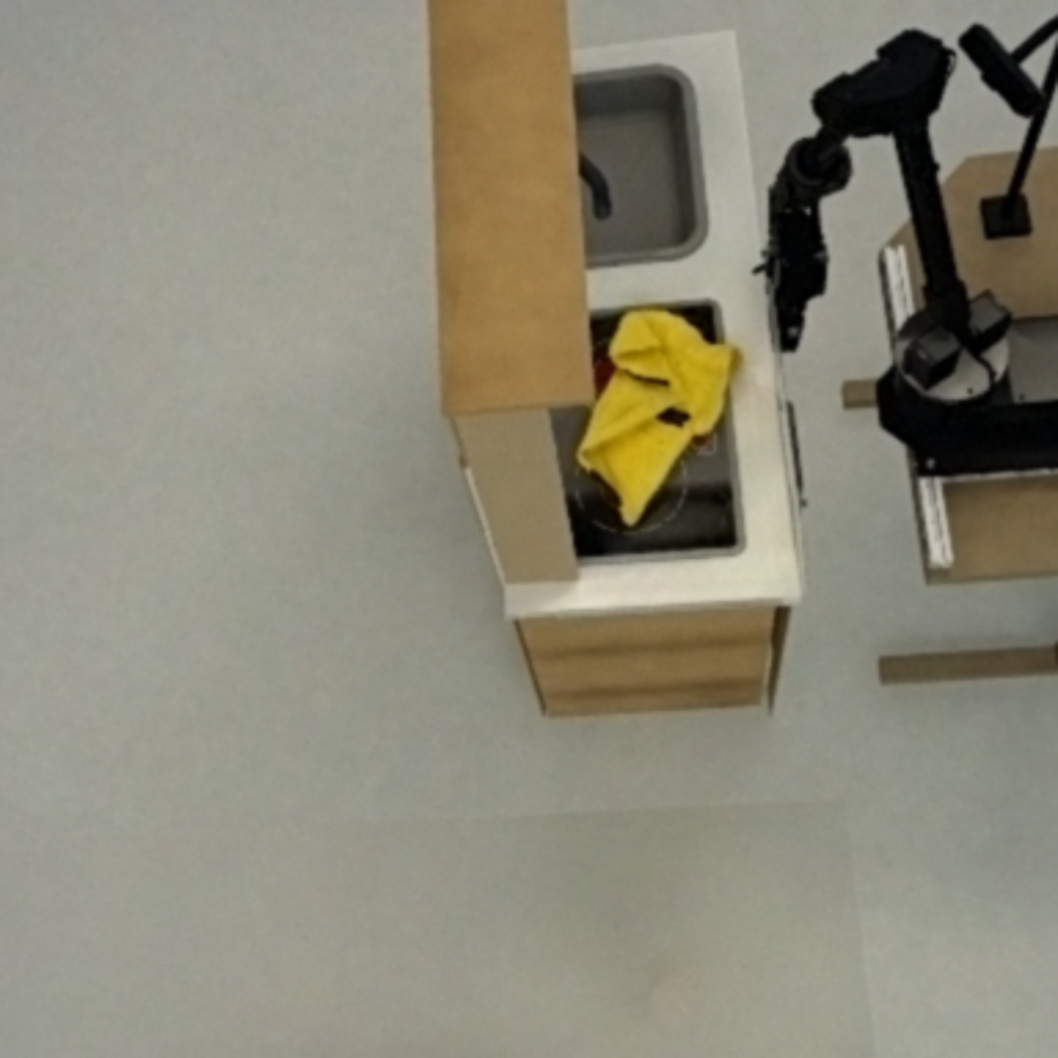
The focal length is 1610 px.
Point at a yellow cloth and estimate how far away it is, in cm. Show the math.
Pixel: (643, 376)
Edges: (614, 492), (689, 325)
Size in the image = sqrt((689 - 614)**2 + (492 - 325)**2) = 183 px
True size ~ 18.9 cm
Depth = focal length * true size / size in the image = 1610 * 18.9 / 183 = 166.3 cm
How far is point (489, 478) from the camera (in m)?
1.335
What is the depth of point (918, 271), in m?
1.640
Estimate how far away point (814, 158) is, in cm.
146.1
